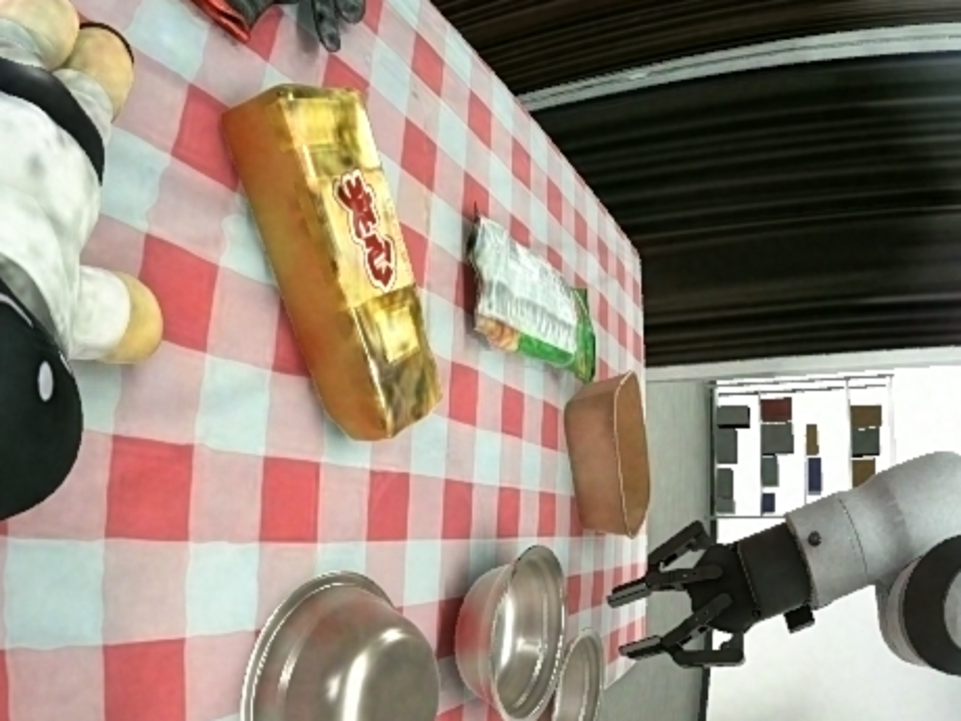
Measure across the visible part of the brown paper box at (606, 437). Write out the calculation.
Actual span ≈ 15.6 cm
Edges: (599, 380), (618, 534)
Span in the image = √((618 - 599)² + (534 - 380)²) = 155 px
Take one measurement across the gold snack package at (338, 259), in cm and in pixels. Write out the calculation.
Actual span ≈ 6.6 cm
Edges: (275, 281), (403, 238)
Span in the image = √((403 - 275)² + (281 - 238)²) = 135 px
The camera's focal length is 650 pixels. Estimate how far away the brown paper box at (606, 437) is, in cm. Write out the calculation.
Depth = focal length · actual span / span in the image = 650 · 15.6 / 155 = 65.4 cm
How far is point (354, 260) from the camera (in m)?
0.285
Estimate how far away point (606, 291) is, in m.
0.781
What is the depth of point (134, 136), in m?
0.227
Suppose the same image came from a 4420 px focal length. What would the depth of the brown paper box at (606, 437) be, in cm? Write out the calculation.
Depth = focal length · actual span / span in the image = 4420 · 15.6 / 155 = 444.9 cm
